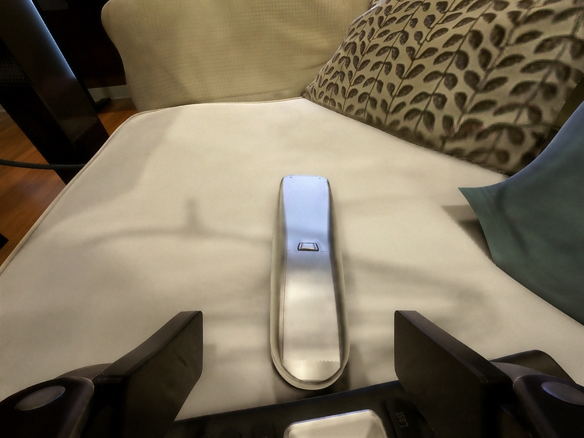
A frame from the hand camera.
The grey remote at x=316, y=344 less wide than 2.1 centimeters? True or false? false
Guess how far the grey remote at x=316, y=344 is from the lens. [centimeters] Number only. 10.1
